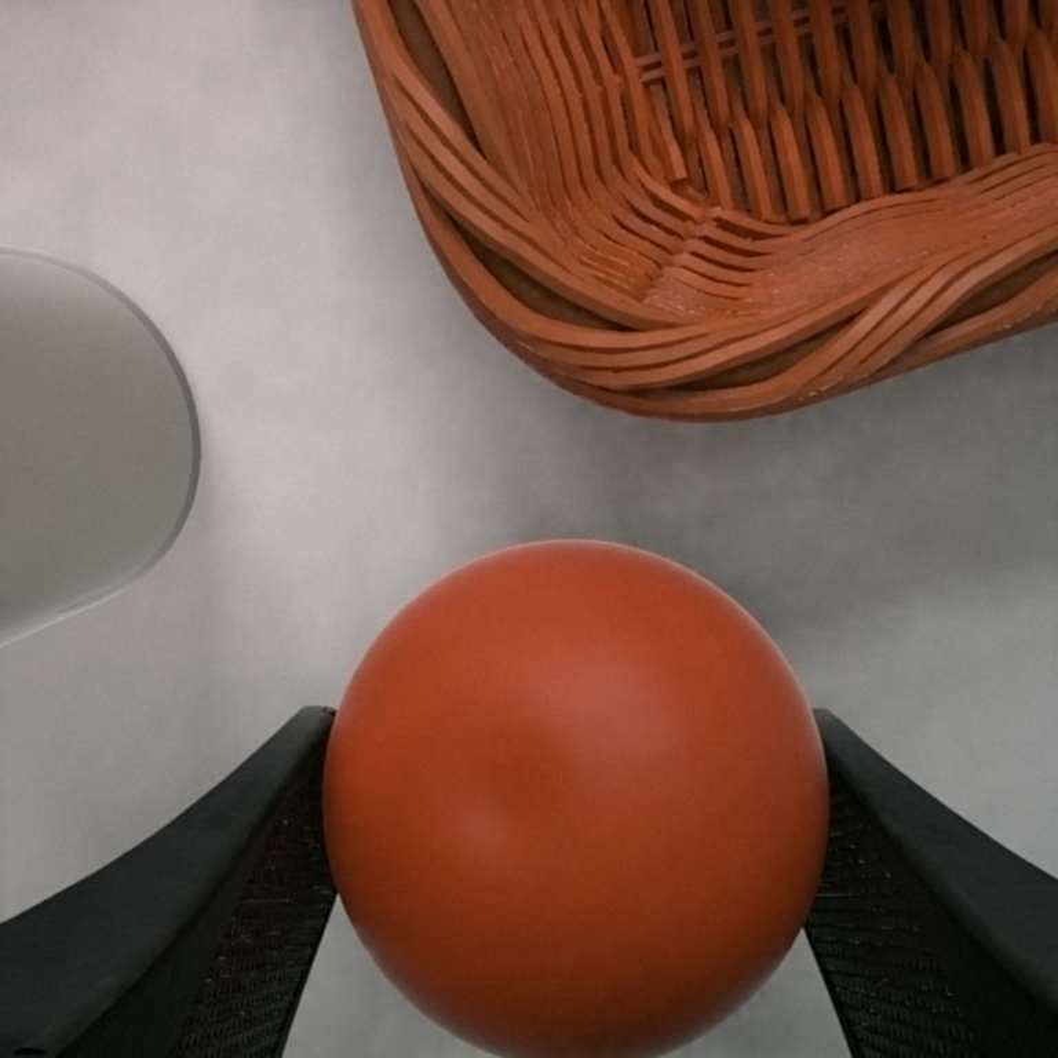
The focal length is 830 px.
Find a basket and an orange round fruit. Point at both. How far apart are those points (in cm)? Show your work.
Basket: pixel (486, 88), depth ≈ 8.3 cm
Orange round fruit: pixel (550, 802), depth ≈ 8.7 cm
Gap in the image plane ≈ 7.2 cm
Depth gap = 8.7 − 8.3 = 0.4 cm
Total distance = √(gap in the image plane² + depth gap²) = √(7.2² + 0.4²) = 7.2 cm
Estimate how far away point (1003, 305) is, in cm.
9.0
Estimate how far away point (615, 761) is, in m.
0.09
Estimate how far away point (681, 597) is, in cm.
9.8
